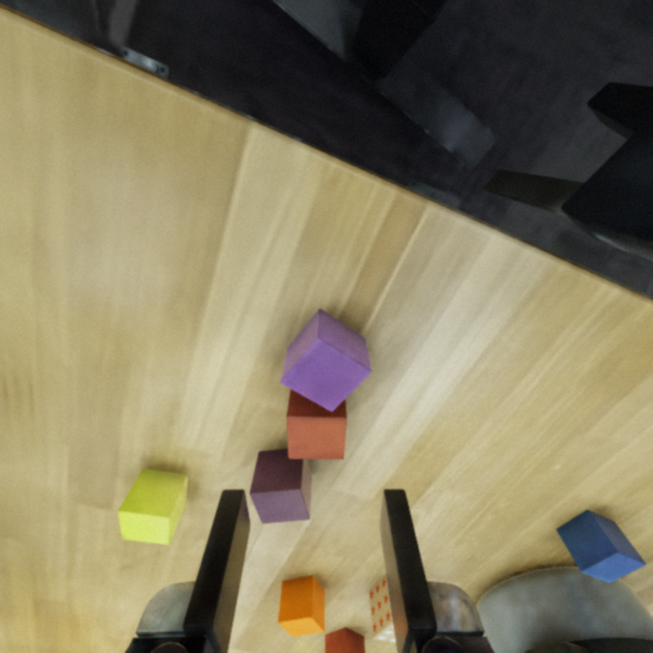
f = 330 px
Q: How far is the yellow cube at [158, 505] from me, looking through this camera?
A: 17.3 centimeters
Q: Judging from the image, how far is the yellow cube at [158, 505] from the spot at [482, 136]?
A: 82.2 centimeters
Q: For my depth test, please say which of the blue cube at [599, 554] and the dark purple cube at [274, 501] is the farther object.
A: the blue cube
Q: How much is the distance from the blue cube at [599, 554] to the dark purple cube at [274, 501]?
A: 19.0 centimeters
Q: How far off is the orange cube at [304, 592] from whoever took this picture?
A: 23.8 centimeters
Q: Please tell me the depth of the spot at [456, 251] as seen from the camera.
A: 12.7 centimeters
